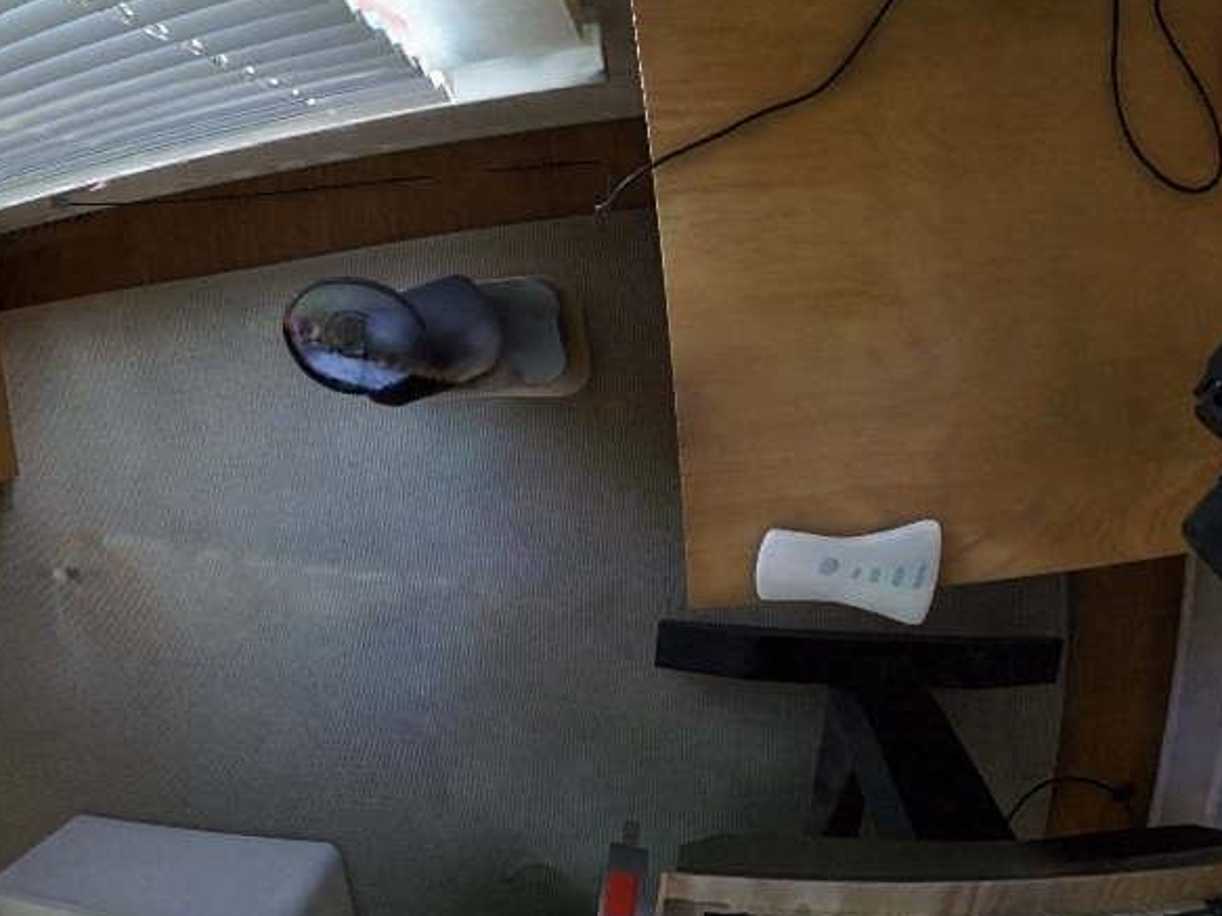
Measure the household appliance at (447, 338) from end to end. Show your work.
True size ≈ 39.2 cm
Edge pixels: (287, 344), (584, 334)
Apparent size = √((584 - 287)² + (344 - 334)²) = 297 px
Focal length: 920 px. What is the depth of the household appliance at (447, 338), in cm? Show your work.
Distance = focal length · true size / apparent size = 920 · 39.2 / 297 = 121.4 cm
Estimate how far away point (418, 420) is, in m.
1.401
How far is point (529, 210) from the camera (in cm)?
133.9
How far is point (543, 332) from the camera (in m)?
1.164
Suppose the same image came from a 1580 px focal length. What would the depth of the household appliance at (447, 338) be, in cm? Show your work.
Distance = focal length · true size / apparent size = 1580 · 39.2 / 297 = 208.5 cm
